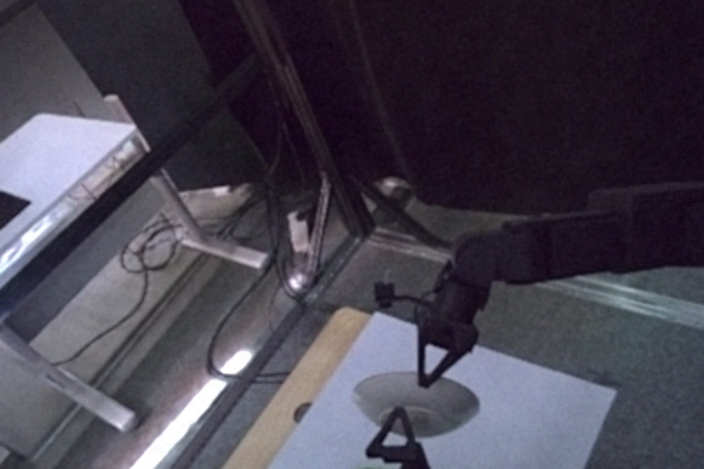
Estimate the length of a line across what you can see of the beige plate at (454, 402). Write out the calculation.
Actual span ≈ 17.3 cm
Edges: (353, 394), (475, 415)
Span in pixels = sqrt((475 - 353)^2 + (415 - 394)^2) = 124 px
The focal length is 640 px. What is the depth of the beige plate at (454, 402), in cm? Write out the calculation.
Depth = focal length * actual span / span in pixels = 640 * 17.3 / 124 = 89.3 cm
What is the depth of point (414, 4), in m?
1.79
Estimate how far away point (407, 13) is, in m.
1.83
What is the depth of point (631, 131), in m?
1.88
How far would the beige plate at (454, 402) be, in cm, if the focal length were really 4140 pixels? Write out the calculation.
Depth = focal length * actual span / span in pixels = 4140 * 17.3 / 124 = 577.6 cm
